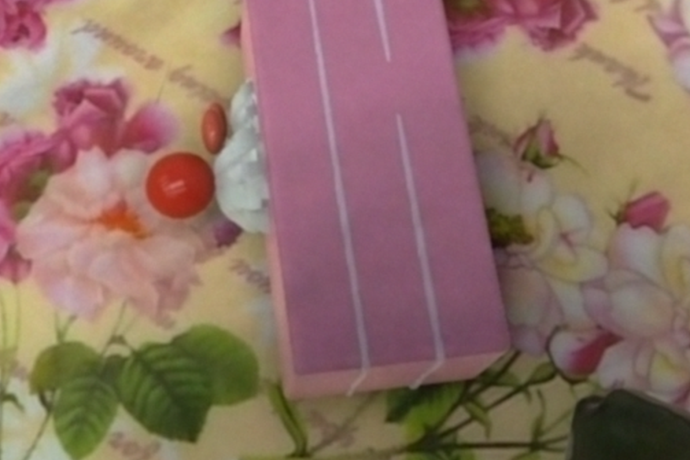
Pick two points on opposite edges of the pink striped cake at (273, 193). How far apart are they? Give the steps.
True size ≈ 5.0 cm
Edges: (162, 216), (473, 153)
Size in the image = sqrt((473 - 162)^2 + (216 - 153)^2) = 317 px
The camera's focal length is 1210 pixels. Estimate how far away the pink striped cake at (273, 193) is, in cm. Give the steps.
Depth = focal length * true size / size in the image = 1210 * 5.0 / 317 = 19.1 cm
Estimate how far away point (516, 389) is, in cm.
19.9
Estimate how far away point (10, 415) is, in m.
0.201
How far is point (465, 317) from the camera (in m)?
0.176
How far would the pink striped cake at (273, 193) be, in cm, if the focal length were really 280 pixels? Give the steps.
Depth = focal length * true size / size in the image = 280 * 5.0 / 317 = 4.4 cm
